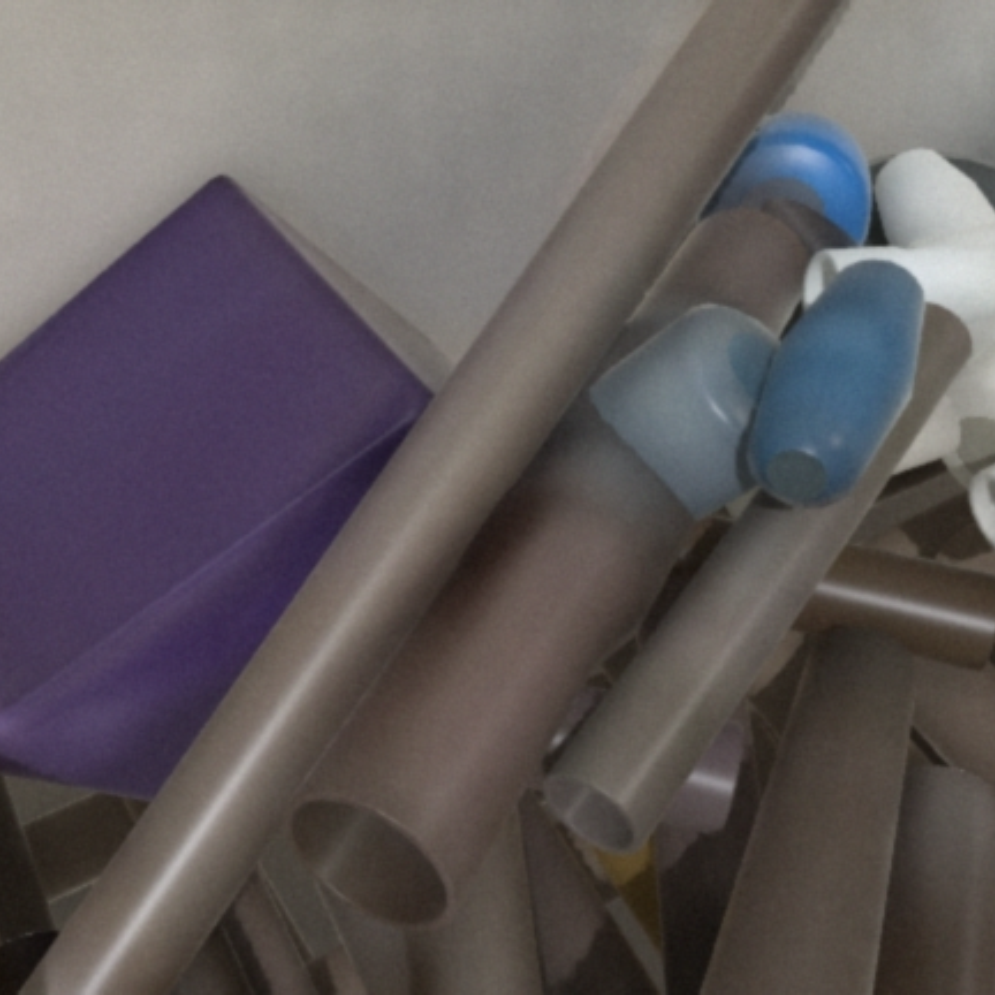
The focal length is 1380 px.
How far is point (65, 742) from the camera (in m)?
0.268
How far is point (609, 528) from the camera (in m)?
0.229
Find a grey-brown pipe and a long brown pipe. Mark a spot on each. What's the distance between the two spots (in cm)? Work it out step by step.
Grey-brown pipe: pixel (699, 699), depth ≈ 22.0 cm
Long brown pipe: pixel (519, 371), depth ≈ 23.2 cm
Gap across the image ≈ 6.0 cm
Depth gap = 23.2 − 22.0 = 1.2 cm
Total distance = √(gap across the image² + depth gap²) = √(6.0² + 1.2²) = 6.1 cm
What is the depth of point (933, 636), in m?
0.273
